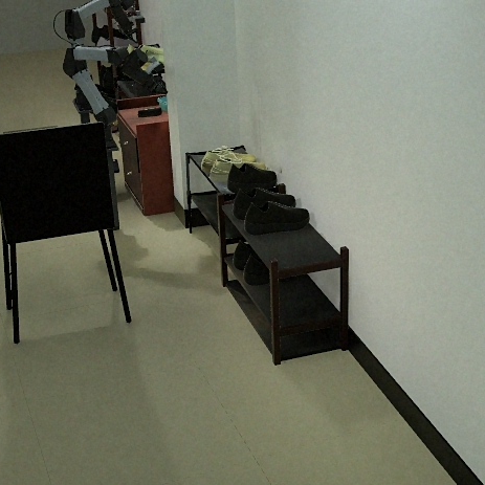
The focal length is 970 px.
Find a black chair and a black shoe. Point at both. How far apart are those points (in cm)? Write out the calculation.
Black chair: at (58, 199), depth ≈ 337.1 cm
Black shoe: at (265, 224), depth ≈ 356.3 cm
Gap across the image ≈ 72.0 cm
Depth gap = 356.3 - 337.1 = 19.2 cm
Distance = sqrt(gap across the image^2 + depth gap^2) = sqrt(72.0^2 + 19.2^2) = 74.5 cm
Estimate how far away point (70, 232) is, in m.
3.434
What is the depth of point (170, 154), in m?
4.595
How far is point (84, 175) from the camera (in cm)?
336.9
